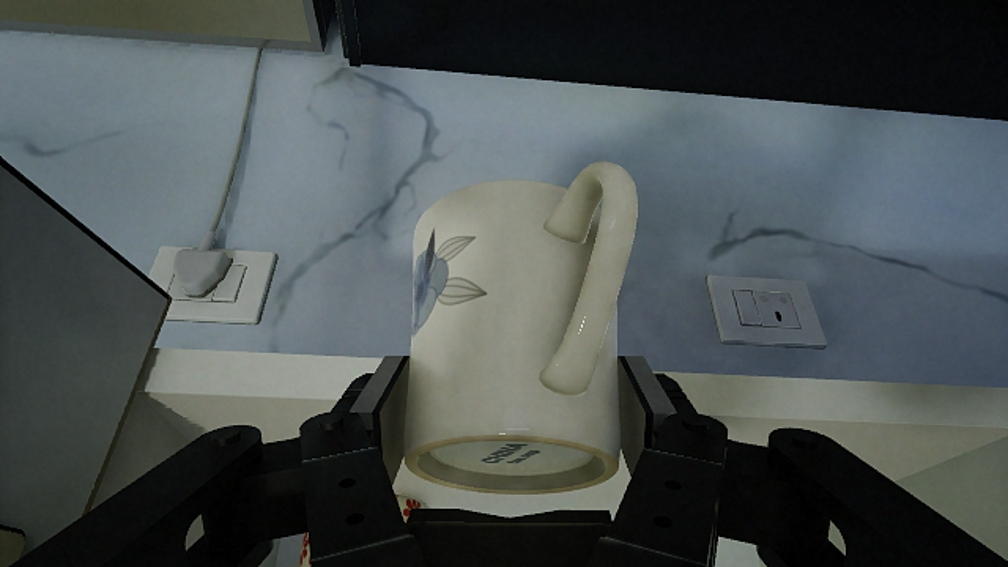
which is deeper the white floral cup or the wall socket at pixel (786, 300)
the wall socket

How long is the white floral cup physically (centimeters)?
8.7 centimetres

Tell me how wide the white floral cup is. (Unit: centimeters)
5.2 centimetres

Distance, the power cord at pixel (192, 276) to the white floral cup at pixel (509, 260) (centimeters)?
52.7 centimetres

